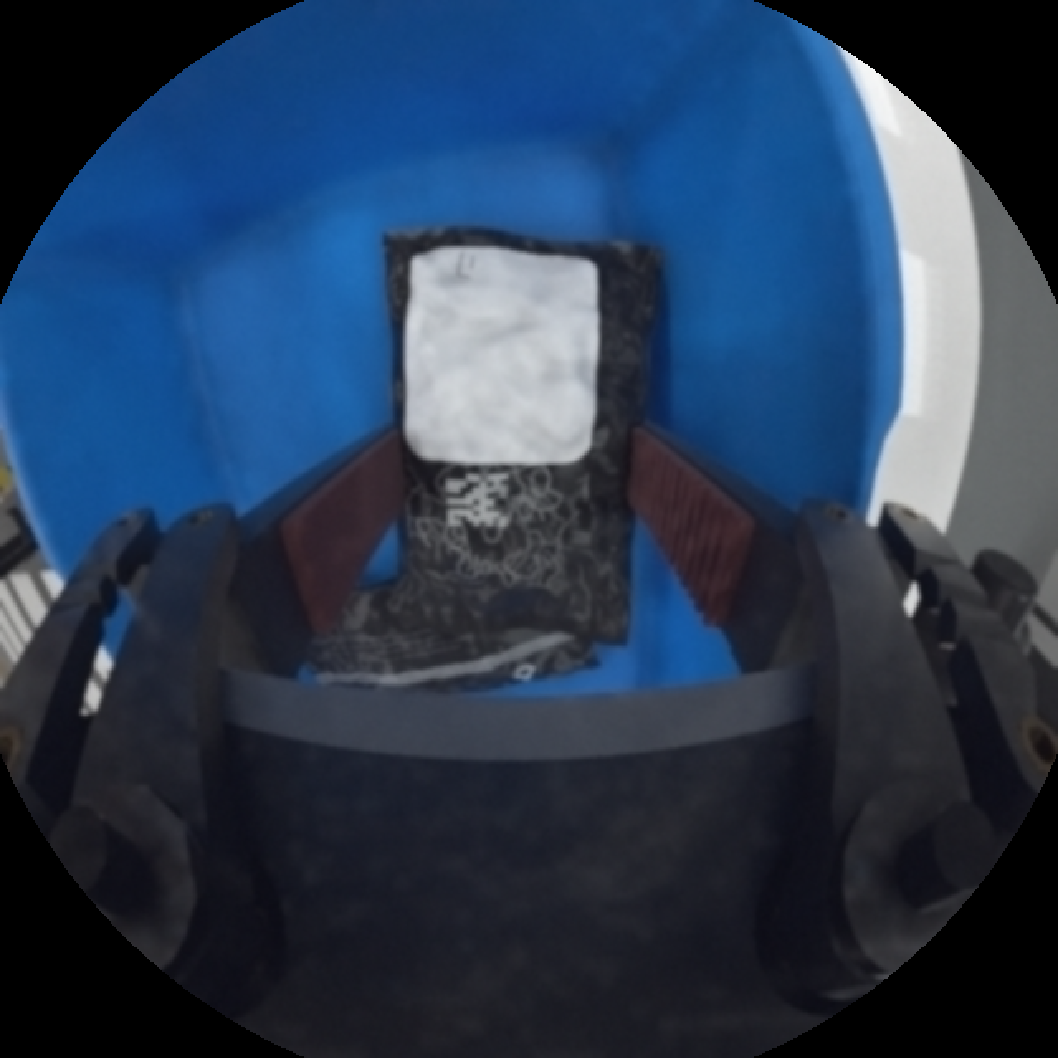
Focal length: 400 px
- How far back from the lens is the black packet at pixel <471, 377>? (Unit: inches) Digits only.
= 3.7
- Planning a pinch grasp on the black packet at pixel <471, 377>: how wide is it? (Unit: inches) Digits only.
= 2.6
